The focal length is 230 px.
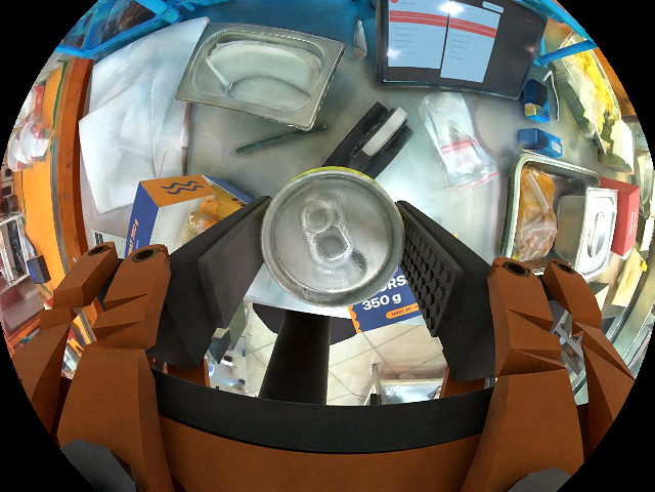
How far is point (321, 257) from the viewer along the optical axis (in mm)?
84

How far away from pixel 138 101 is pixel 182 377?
0.434 m

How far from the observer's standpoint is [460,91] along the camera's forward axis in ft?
0.815

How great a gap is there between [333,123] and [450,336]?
29.9cm

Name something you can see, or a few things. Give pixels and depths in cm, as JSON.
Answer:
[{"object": "steel pan", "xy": [570, 242], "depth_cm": 25.7}, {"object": "drink can", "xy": [349, 228], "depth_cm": 8.0}, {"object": "clear zip bag", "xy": [456, 124], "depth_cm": 25.7}]

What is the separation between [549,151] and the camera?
21.5 centimetres

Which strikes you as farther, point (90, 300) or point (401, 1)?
point (401, 1)

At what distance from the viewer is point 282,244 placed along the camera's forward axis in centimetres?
8.3

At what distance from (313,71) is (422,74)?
14.7 cm

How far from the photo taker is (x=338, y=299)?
0.290 feet

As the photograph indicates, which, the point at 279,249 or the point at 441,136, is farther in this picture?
the point at 441,136

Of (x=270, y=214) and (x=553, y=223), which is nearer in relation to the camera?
(x=270, y=214)

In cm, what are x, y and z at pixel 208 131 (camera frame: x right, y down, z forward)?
(-17.9, -17.1, 28.6)

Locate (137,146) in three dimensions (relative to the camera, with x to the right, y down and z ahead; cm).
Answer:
(-31.7, -16.6, 26.9)

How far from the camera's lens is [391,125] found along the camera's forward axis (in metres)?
0.192

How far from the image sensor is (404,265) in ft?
0.258

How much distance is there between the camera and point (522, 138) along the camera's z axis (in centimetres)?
24.4

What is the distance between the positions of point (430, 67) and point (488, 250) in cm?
30.0
